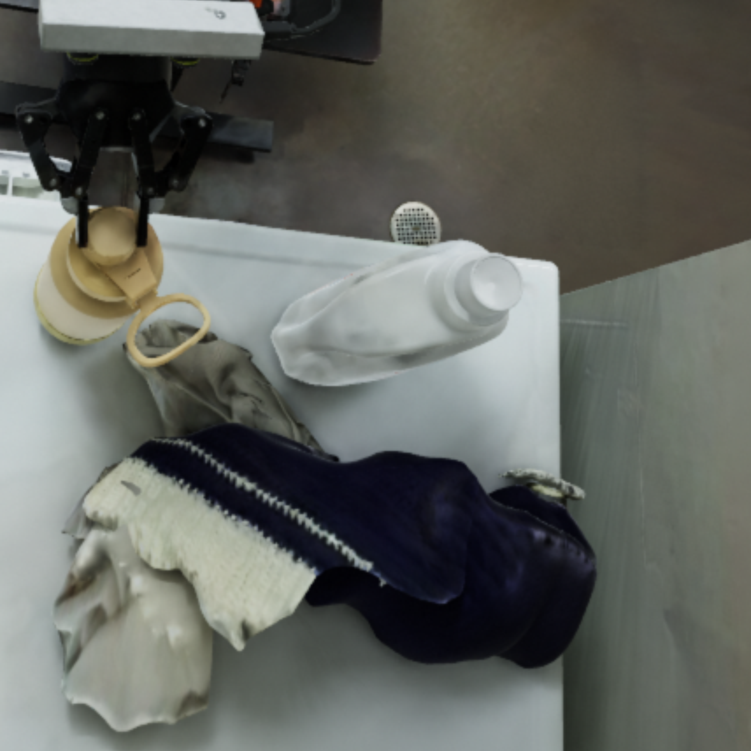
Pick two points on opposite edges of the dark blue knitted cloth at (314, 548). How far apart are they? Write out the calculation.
Real size ≈ 48.3 cm
Edges: (86, 513), (592, 591)
Size in pixels = sqrt((592 - 86)^2 + (591 - 513)^2) = 512 px
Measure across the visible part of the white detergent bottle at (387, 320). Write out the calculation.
Real size ≈ 9.7 cm
Edges: (369, 265), (405, 371)
Size in pixels = sqrt((405 - 369)^2 + (371 - 265)^2) = 112 px
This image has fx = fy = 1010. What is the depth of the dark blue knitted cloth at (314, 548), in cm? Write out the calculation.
Depth = focal length * real size / size in pixels = 1010 * 48.3 / 512 = 95.3 cm
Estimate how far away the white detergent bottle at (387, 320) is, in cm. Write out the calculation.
Depth = focal length * real size / size in pixels = 1010 * 9.7 / 112 = 87.5 cm
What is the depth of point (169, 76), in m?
0.699
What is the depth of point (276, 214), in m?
2.271
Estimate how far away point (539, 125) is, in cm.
250.1
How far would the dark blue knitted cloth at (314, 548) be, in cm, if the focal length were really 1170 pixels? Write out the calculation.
Depth = focal length * real size / size in pixels = 1170 * 48.3 / 512 = 110.4 cm
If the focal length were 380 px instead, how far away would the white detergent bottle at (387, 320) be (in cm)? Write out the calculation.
Depth = focal length * real size / size in pixels = 380 * 9.7 / 112 = 32.9 cm
